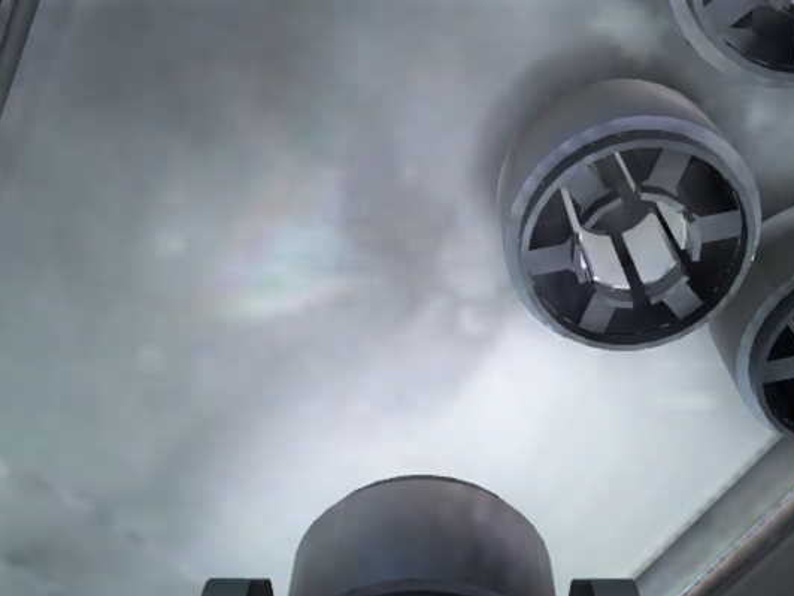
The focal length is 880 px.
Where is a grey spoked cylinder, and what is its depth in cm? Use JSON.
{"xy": [593, 126], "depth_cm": 11.5}
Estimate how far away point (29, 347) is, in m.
0.16
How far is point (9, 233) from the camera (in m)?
0.15
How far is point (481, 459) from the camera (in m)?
0.17
